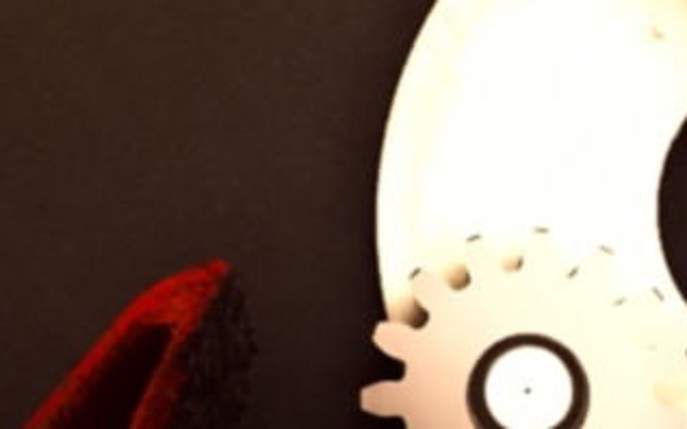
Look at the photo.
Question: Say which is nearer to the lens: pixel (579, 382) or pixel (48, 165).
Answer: Pixel (579, 382).

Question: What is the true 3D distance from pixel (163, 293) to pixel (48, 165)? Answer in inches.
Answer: 3.6 inches.

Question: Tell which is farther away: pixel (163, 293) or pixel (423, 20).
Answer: Pixel (423, 20).

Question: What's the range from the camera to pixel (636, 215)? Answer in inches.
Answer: 6.4 inches.

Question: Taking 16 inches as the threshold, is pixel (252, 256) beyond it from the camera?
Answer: No.

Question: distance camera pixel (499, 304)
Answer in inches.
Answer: 5.4 inches.

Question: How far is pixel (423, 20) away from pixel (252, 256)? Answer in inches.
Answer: 1.9 inches.

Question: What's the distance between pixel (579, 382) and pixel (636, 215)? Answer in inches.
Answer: 1.4 inches.

